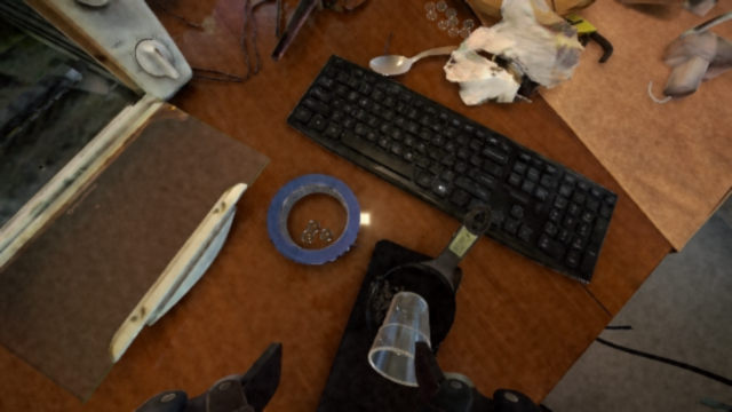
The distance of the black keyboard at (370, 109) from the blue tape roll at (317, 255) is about 21.1 cm.
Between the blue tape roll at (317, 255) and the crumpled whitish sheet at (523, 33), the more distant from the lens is the crumpled whitish sheet.
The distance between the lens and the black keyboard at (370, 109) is 31.6 cm.
